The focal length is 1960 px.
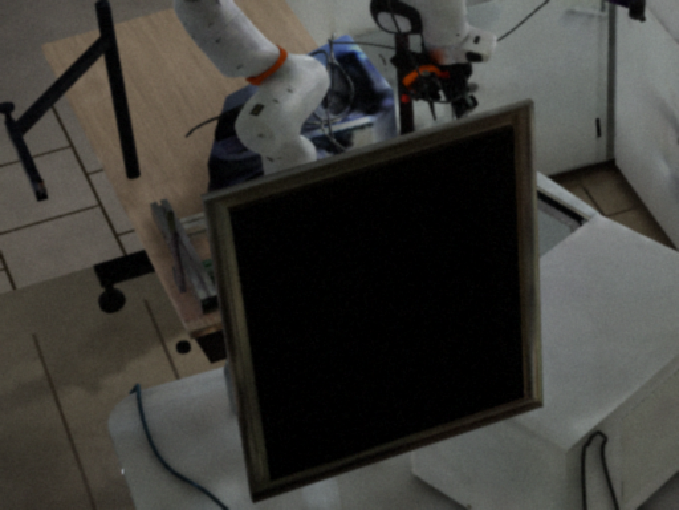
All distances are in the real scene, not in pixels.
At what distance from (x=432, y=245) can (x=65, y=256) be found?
9.124 feet

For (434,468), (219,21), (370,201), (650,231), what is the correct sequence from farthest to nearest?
(650,231) → (219,21) → (434,468) → (370,201)

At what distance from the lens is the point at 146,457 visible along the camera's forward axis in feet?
12.173

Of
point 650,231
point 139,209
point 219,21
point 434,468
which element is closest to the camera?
point 434,468

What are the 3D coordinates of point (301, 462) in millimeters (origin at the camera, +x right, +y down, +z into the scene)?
(-56, 310, 2925)

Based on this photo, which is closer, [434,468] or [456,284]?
[456,284]

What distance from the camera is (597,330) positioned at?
3.428m

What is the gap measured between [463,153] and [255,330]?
0.381 meters

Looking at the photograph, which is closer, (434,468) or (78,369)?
(434,468)

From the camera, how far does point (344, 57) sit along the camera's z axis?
4428 mm

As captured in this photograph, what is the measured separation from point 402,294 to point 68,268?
2.693 meters

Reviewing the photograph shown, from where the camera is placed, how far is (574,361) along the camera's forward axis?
337.1cm

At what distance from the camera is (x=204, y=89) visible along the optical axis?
461.8 centimetres

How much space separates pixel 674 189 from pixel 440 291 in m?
2.293

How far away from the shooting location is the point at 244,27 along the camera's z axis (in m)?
3.807

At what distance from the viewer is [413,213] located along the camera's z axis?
272.5 cm

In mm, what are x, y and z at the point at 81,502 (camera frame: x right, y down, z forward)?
(-616, 591, 4675)

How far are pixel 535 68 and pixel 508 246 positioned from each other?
7.815ft

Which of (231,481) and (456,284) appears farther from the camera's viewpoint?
(231,481)

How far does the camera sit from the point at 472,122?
2688mm

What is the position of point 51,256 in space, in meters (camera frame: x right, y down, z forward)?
(-0.797, 0.005, 5.412)

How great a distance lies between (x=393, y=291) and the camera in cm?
279.5

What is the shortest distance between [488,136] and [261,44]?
47.51 inches
